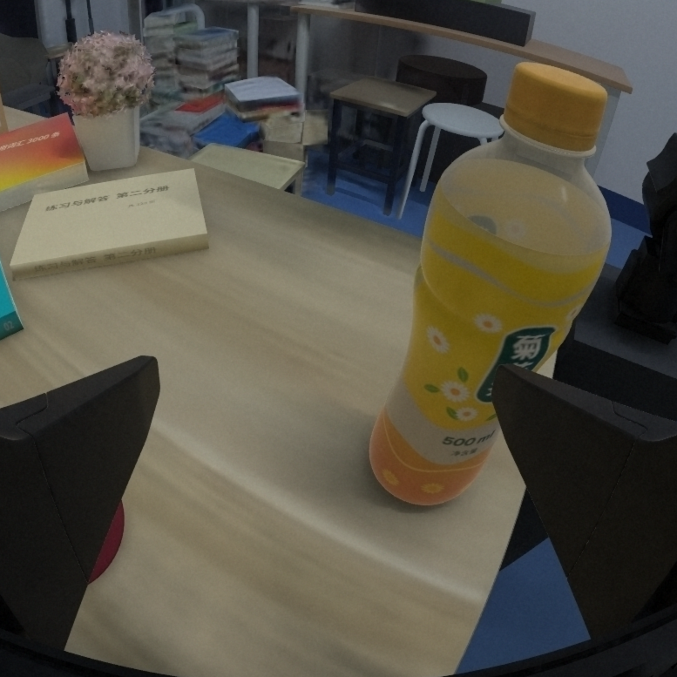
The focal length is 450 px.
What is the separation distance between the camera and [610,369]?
1.133ft

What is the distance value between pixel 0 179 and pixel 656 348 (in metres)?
0.71

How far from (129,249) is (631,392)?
458 mm

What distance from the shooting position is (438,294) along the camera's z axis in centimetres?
14.5

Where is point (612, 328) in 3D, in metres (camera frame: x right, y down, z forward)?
(0.244, 0.001, 0.356)

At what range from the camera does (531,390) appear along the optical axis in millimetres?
97

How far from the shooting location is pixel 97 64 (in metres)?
0.36

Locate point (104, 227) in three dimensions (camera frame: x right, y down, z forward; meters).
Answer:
(-0.213, -0.094, 0.365)

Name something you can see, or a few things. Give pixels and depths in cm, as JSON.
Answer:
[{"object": "yellow tea bottle", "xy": [528, 261], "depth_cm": 11.6}, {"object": "orange book", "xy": [45, 151], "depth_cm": 45.2}, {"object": "potted pink flowers", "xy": [104, 92], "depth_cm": 37.9}, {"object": "cream book", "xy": [165, 198], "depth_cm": 40.5}]

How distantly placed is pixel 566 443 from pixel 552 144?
77 millimetres

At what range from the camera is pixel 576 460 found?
8.1 cm

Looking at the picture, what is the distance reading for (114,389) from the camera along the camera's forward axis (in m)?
0.08

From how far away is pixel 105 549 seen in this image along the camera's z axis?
7.99 inches

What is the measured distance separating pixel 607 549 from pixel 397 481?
0.524ft

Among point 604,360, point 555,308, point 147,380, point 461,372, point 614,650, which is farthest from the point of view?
point 604,360

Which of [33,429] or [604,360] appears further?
[604,360]

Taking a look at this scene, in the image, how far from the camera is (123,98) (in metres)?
0.41

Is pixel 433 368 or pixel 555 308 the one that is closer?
pixel 555 308
